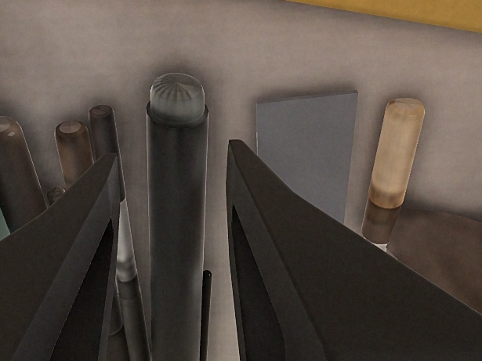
1. Want to know: the thick dark marker at column 175, row 194 or the tan cylindrical handle at column 389, row 183, nearer the gripper tips?
The thick dark marker.
2. How far does the arm still need to advance before the fingertips are even with point column 371, row 9?
8 millimeters.
3. Figure out the distance from the fingertips to point column 382, row 214.
68 millimeters.
4. How far do I shift left or right to line up with point column 371, row 9?
40 millimeters to the right.
